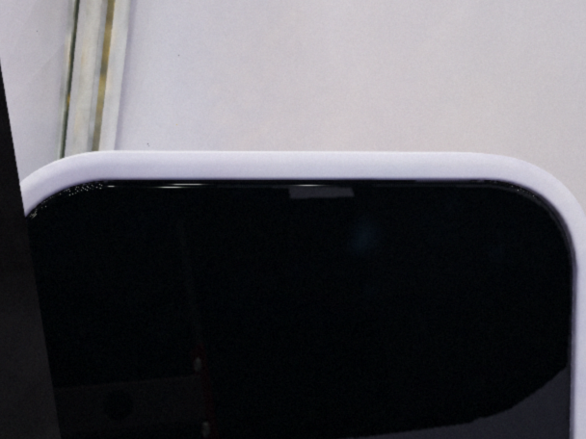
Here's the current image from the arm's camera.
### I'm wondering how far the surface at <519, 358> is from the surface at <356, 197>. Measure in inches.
1.1 in

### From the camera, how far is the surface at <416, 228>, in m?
0.133 m

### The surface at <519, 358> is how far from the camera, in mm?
137 mm

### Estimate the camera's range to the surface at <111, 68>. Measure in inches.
26.6 in

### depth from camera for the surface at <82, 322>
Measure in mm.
127 mm

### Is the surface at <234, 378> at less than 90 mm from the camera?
No

